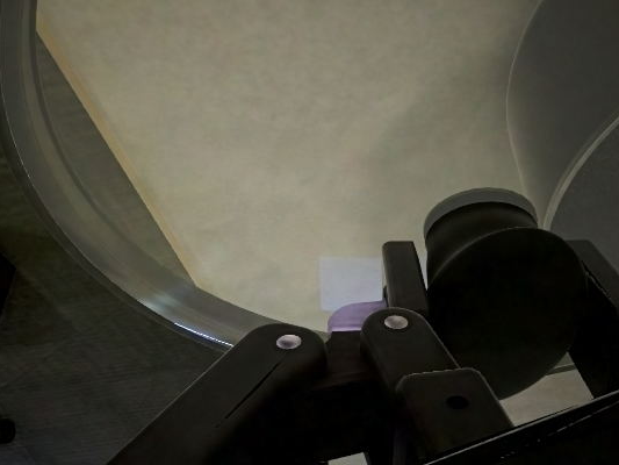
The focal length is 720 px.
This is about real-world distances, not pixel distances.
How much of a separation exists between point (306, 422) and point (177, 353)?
135.9 centimetres

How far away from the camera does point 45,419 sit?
165.9 cm

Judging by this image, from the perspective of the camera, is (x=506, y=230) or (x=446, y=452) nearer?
(x=446, y=452)

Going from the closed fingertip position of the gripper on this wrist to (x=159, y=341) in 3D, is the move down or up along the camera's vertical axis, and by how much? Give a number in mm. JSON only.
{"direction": "down", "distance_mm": 199}

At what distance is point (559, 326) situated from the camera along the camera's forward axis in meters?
0.147

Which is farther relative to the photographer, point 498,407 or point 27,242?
point 27,242

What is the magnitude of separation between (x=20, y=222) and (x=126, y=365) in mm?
448

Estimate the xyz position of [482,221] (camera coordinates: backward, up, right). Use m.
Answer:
(-0.151, 0.002, 0.037)

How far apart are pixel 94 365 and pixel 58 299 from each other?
234 mm

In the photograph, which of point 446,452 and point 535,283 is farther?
point 535,283

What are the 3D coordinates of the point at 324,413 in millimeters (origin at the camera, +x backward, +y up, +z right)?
(-117, -29, 2)

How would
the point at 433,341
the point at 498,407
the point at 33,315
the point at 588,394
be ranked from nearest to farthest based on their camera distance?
the point at 498,407, the point at 433,341, the point at 588,394, the point at 33,315

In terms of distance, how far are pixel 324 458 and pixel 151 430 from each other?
0.116ft

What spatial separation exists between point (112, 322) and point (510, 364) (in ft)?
4.154

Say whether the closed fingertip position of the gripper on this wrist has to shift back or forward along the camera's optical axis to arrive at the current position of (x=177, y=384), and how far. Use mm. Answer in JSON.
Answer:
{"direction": "forward", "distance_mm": 1361}

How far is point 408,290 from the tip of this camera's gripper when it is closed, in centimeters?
3.6

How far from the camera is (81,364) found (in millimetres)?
1468

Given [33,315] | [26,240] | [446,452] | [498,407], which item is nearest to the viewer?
[446,452]

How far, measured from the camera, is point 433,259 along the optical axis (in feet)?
0.520

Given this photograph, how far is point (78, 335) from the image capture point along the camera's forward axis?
138.4 centimetres

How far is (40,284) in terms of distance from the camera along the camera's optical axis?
4.128ft

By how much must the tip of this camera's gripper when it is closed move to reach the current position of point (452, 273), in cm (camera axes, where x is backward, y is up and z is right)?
(3.1, 0.3, -1.4)

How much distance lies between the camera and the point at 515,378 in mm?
164

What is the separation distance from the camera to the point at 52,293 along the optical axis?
1.279m

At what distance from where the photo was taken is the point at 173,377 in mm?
1506

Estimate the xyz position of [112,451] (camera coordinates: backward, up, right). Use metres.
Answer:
(-1.795, -0.541, -0.487)

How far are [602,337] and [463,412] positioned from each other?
0.190 ft
